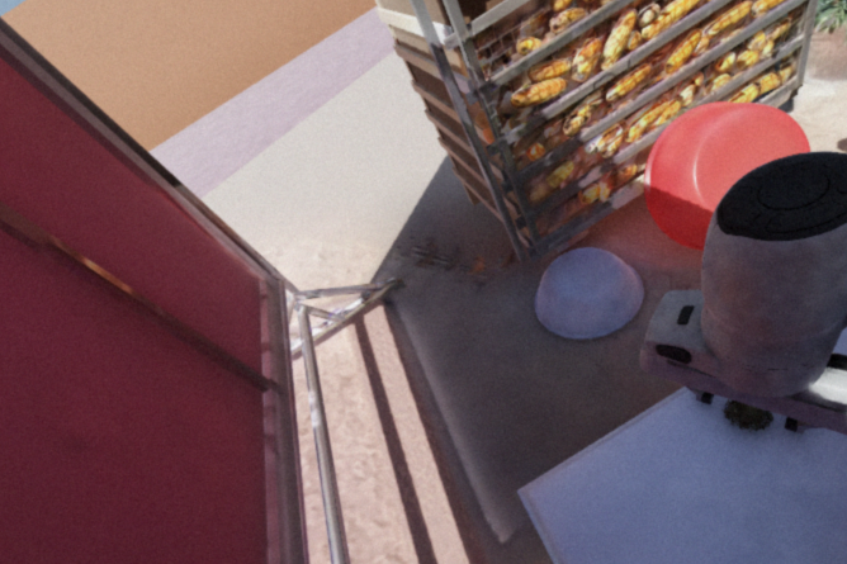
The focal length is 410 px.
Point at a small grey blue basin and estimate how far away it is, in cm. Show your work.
Location: (578, 287)
Edge pixels: (546, 269), (627, 323)
Size in pixels = sqrt((627 - 546)^2 + (323 - 269)^2) = 97 px
Actual size: about 29.9 cm
Depth = focal length * actual size / size in pixels = 410 * 29.9 / 97 = 126.4 cm
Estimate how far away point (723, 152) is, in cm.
106.8
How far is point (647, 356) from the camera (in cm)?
41.6
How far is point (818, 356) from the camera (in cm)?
29.0
